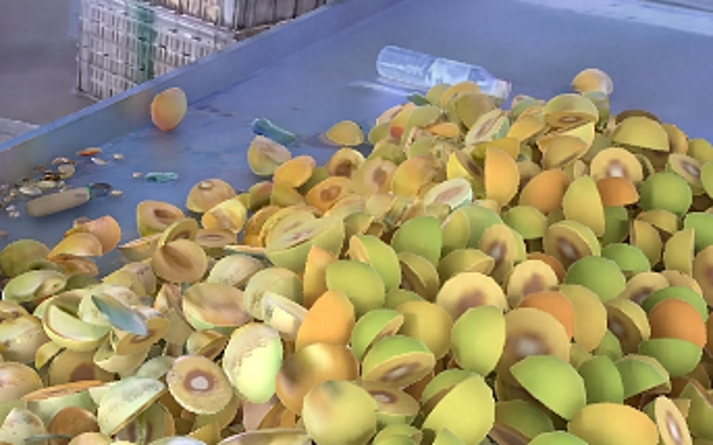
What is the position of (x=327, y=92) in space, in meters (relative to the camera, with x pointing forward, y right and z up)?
(2.001, -0.046, 0.202)

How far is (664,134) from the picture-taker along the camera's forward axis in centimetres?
141.8

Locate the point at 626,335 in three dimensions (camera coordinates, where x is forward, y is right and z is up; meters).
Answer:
(1.154, 0.239, -0.101)

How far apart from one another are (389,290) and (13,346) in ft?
1.103

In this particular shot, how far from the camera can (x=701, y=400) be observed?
1.045m

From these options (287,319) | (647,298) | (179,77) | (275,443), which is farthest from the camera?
(179,77)

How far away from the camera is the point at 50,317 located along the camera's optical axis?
1072mm

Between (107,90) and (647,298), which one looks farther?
(107,90)

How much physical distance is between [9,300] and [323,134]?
2.369 ft

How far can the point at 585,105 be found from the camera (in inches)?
55.85

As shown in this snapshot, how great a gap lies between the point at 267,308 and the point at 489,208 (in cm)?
33.1

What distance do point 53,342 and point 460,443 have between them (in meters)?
0.410

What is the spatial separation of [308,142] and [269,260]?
2.242 ft

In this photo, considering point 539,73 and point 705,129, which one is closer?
point 705,129

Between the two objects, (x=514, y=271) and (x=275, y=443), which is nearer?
(x=275, y=443)

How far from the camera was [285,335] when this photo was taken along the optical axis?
970 mm

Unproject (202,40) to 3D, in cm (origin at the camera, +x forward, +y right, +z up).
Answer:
(275.4, -33.1, 39.1)

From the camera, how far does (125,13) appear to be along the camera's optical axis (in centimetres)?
288.2

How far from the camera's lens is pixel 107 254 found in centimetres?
138.4

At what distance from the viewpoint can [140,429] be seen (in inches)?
37.77

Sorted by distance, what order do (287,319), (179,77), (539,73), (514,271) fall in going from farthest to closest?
(539,73) → (179,77) → (514,271) → (287,319)

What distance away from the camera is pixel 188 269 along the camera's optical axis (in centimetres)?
122.4

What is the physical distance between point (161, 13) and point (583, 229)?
1750 millimetres
